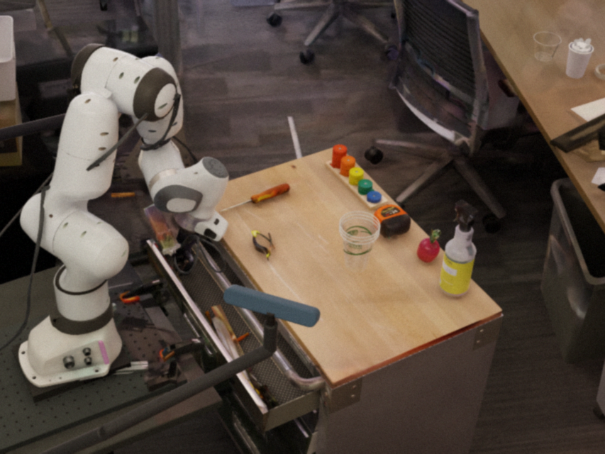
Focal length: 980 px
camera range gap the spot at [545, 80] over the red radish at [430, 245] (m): 0.98
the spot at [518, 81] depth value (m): 3.28
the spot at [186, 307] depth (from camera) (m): 2.32
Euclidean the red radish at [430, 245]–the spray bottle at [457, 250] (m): 0.14
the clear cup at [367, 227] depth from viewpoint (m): 2.29
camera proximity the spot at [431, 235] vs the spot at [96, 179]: spot at [96, 179]
